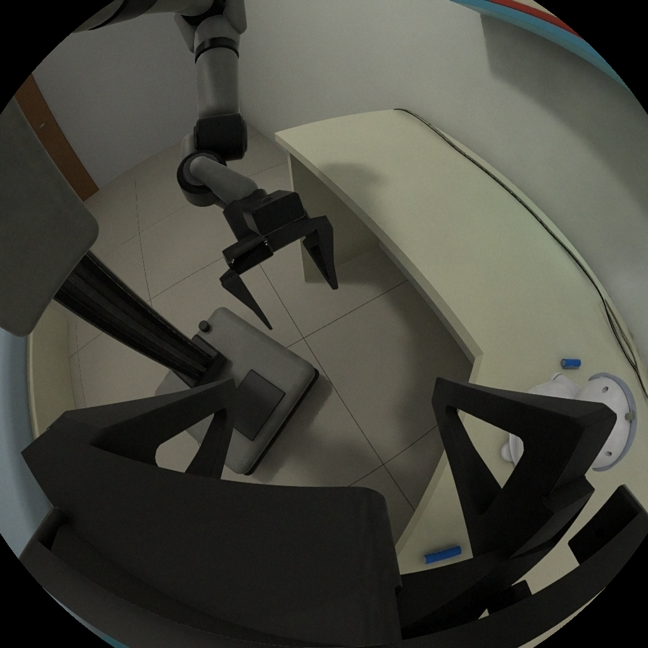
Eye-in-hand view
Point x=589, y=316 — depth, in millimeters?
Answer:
355 mm.
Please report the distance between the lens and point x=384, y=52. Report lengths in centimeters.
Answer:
53 cm.
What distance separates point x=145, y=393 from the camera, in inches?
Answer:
40 in.
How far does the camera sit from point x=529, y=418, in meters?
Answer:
0.05 m.
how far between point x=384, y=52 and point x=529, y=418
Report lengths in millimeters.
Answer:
1052 mm.
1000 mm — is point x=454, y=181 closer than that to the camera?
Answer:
Yep.
